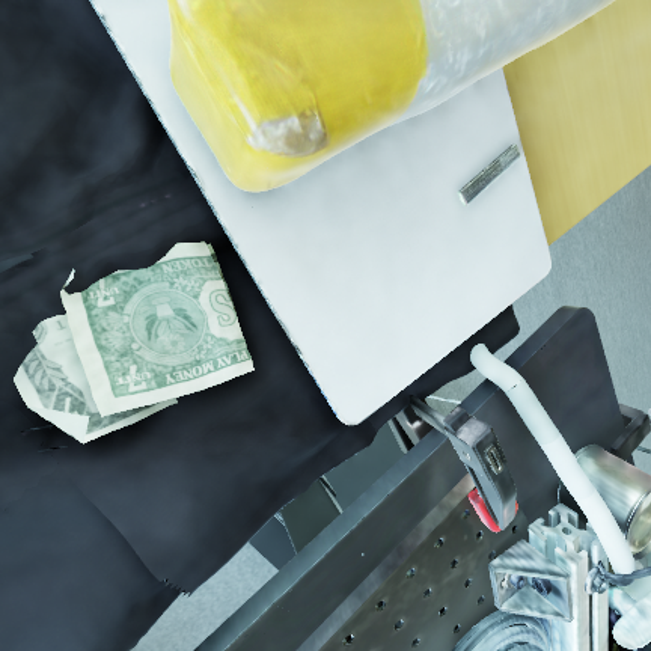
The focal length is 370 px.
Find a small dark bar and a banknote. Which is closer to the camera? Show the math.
Small dark bar: at (489, 174), depth ≈ 23.3 cm
Banknote: at (143, 332), depth ≈ 16.3 cm
Comparison: 16.3 < 23.3
Closer to the camera: banknote
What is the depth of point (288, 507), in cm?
52.3
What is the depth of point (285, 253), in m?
0.183
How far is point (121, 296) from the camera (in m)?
0.161
